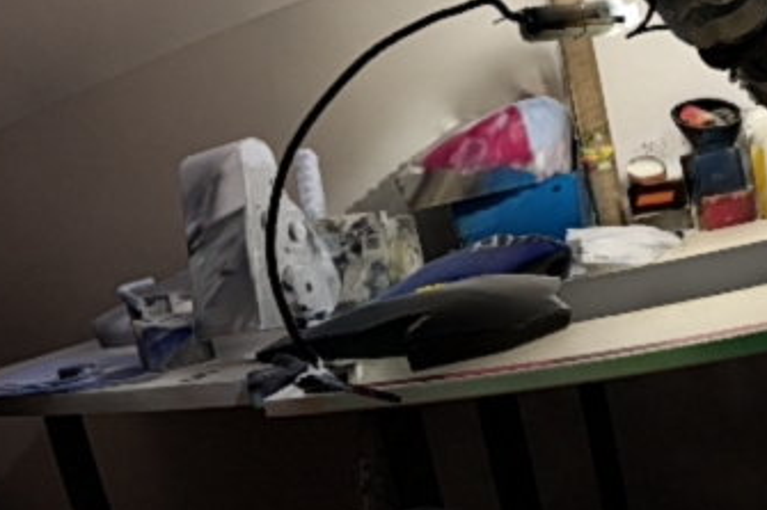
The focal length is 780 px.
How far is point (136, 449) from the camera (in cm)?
185.0
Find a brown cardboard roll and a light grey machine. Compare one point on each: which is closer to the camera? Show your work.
Brown cardboard roll: at (584, 78), depth ≈ 130.8 cm
Light grey machine: at (227, 287), depth ≈ 101.7 cm
Comparison: 101.7 < 130.8
Closer: light grey machine
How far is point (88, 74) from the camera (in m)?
1.821
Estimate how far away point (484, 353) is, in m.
0.718
